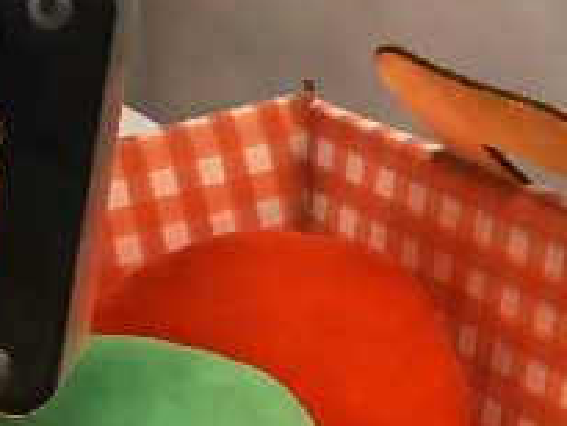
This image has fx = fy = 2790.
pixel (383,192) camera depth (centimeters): 53.5
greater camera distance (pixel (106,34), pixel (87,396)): pixel (87,396)
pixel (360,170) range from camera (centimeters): 54.1
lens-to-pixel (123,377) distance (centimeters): 41.4
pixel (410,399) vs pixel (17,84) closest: pixel (17,84)
